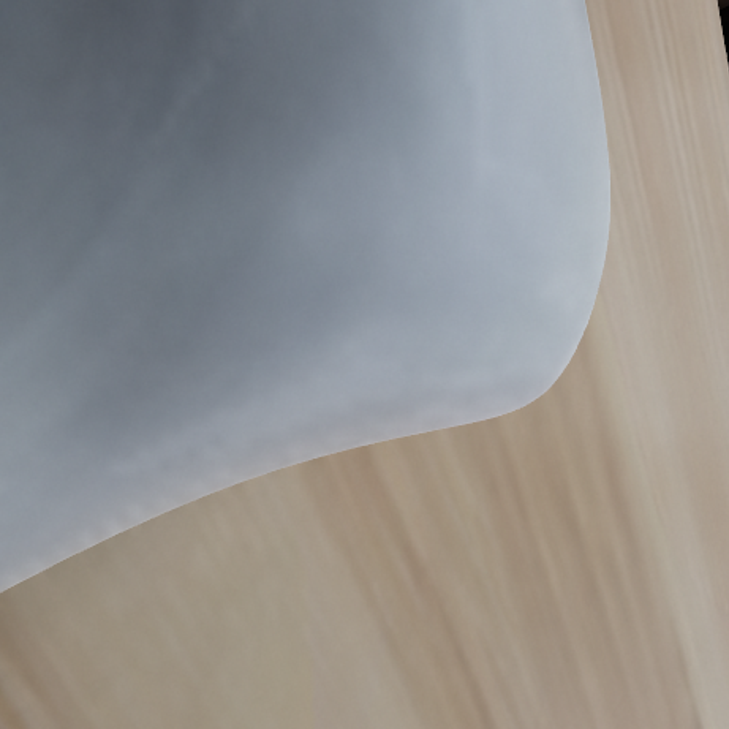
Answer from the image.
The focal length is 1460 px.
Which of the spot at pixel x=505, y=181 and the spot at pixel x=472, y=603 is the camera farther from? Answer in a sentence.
The spot at pixel x=472, y=603 lies farther out.
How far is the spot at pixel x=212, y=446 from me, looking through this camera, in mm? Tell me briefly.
Roughly 108mm from the viewpoint.
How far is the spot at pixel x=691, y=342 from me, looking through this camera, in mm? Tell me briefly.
Estimated at 307mm.
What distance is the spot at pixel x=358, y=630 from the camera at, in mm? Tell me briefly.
Maybe 214mm.
